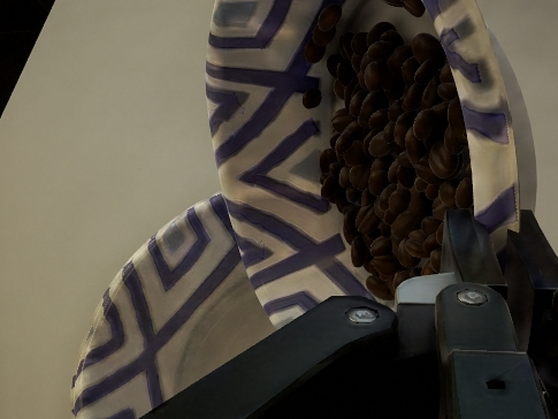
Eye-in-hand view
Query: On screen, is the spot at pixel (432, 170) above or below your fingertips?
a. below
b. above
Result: b. above
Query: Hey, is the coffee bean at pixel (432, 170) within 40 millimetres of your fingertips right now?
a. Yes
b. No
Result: b. No
